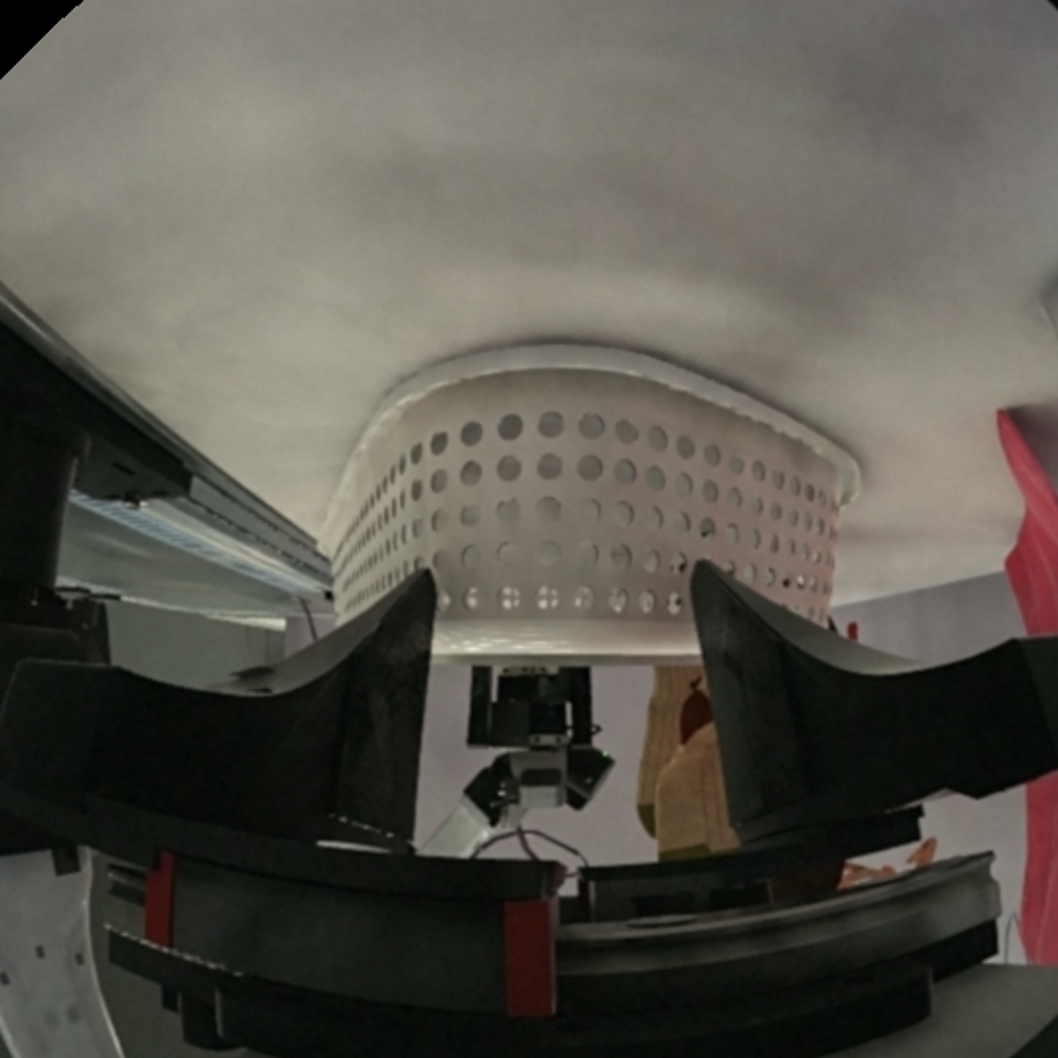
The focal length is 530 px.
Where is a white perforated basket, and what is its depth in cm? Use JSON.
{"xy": [385, 440], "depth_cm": 19.2}
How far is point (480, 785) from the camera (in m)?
0.572
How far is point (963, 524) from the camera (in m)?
0.302
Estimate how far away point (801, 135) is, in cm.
6.3
